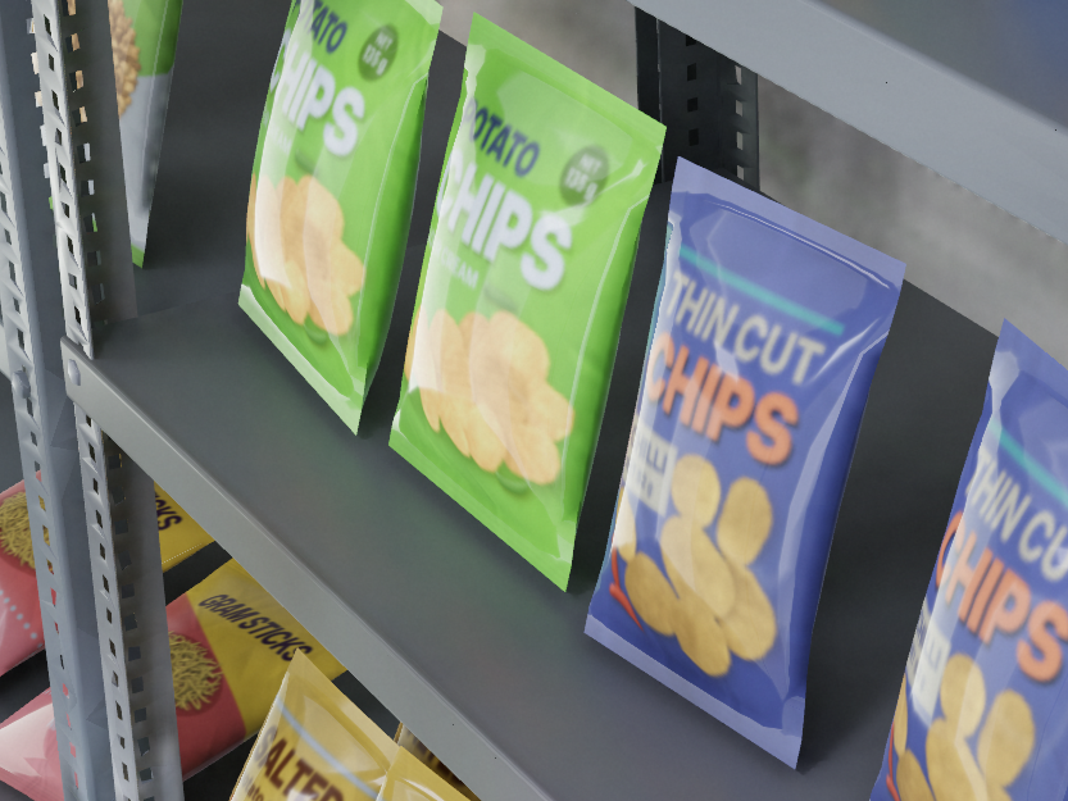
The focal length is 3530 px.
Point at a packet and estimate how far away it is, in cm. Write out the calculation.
Location: (541, 236)
Endpoints: (478, 520), (570, 69)
Size in pixels = √((570 - 478)² + (520 - 69)²) = 460 px
Real size ≈ 20.3 cm
Distance from the camera = focal length × real size / size in pixels = 3530 × 20.3 / 460 = 155.8 cm
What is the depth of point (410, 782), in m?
1.74
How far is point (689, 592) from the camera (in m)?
1.36
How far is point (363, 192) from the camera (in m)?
1.58
